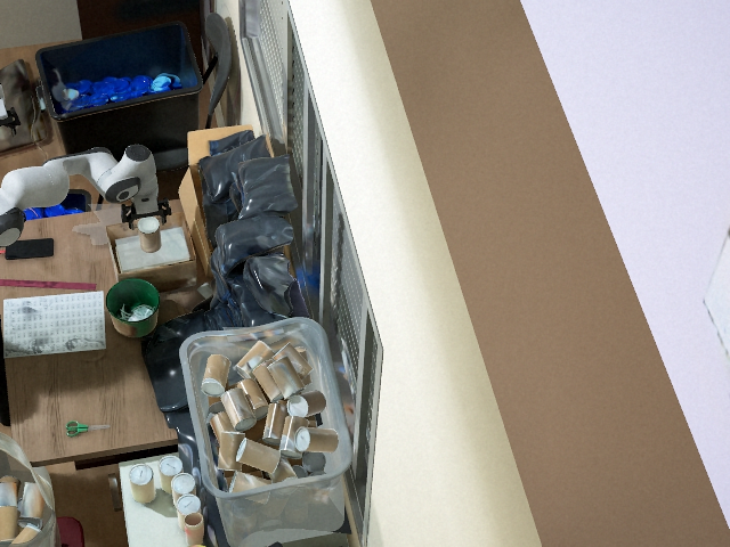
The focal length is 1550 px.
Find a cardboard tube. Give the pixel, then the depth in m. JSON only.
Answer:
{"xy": [219, 378], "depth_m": 4.171}

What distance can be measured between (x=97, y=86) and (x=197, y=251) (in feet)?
3.581

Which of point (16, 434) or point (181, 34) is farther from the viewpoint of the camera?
point (181, 34)

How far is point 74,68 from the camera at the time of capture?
216.85 inches

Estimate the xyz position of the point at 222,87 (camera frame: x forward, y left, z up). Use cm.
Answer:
(527.8, 48.3, 63.4)

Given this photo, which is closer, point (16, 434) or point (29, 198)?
point (29, 198)

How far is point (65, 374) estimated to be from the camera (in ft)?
14.904

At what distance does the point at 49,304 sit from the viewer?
15.374 ft

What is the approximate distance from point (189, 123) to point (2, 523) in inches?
69.58

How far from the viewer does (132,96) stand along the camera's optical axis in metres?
5.633

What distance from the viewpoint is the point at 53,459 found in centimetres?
437.5

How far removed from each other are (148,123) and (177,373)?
125.4cm

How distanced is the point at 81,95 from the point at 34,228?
0.850 m

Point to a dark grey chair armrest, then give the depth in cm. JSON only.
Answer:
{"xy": [216, 37], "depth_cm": 548.9}

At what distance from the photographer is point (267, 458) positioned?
4004 millimetres

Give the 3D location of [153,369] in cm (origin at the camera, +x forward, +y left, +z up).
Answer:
(452.6, 61.7, -28.1)

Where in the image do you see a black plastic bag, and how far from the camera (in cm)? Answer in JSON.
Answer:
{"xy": [270, 274], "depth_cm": 434.2}

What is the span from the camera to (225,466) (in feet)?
13.273

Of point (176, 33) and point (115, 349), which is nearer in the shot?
point (115, 349)

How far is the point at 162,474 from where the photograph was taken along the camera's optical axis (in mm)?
4317
